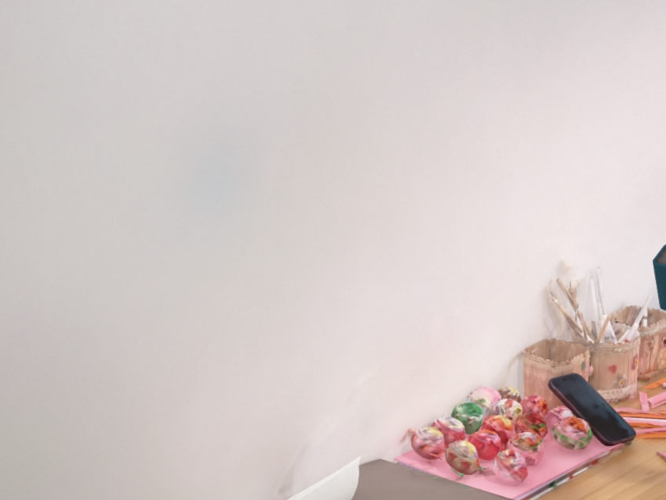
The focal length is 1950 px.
**Question:** please estimate depth for the dark phone near (568,388)
A) 302 cm B) 495 cm
**Answer:** A)

**Question:** Estimate, in the real 3D scene, the distance from the dark phone near (568,388) to the point at (554,423).
A) 4 cm B) 7 cm C) 14 cm D) 28 cm
**Answer:** B)

**Question:** is the point at (572,320) closer than 700 cm to the camera
A) Yes B) No
**Answer:** A)

**Question:** What's the z-distance of the point at (518,411) from the camera?
A) 297 cm B) 179 cm
**Answer:** A)

**Question:** How far does the camera sit from the point at (660,293)?
A) 154 cm B) 266 cm C) 89 cm
**Answer:** B)

**Question:** The point at (663,290) vs the point at (539,385): is the first one nearer the camera?
A) Yes B) No
**Answer:** A)

**Question:** the depth at the point at (554,423)?
A) 579 cm B) 297 cm C) 153 cm D) 78 cm
**Answer:** B)

**Question:** Estimate how far from the lens the point at (493,412) is.
A) 297 cm B) 622 cm C) 1300 cm D) 2719 cm
**Answer:** A)

